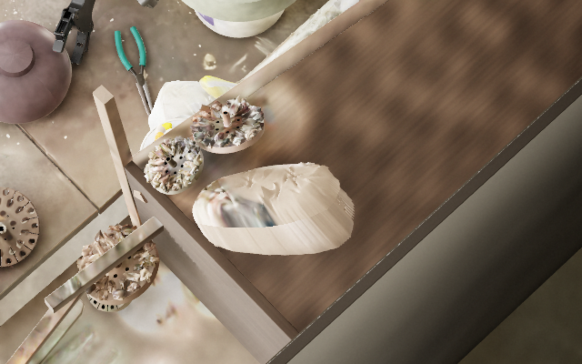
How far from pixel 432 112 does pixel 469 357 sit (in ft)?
3.38

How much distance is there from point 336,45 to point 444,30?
19.0 cm

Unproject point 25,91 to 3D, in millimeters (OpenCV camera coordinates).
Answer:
(-459, -156, 3934)

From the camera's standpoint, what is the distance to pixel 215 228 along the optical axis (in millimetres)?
3728

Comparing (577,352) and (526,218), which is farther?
(577,352)

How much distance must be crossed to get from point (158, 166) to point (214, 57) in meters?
0.38

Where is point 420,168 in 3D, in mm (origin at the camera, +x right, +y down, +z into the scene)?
(217, -22, 3820)

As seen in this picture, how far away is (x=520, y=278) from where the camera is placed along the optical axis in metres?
4.44

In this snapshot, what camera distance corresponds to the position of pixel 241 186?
3.76 meters

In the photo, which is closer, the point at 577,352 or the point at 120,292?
the point at 120,292

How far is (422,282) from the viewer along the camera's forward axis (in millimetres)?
3533

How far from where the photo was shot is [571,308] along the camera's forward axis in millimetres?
4802

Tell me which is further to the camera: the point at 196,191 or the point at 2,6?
the point at 2,6

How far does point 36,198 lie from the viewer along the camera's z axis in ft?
12.99

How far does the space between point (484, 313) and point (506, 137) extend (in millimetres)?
671

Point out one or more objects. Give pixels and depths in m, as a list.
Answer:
- needle nose pliers [140,77]: 4.030 m
- brown slotted disc [5,202]: 3.902 m

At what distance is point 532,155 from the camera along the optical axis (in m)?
3.39

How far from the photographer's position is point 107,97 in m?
3.58
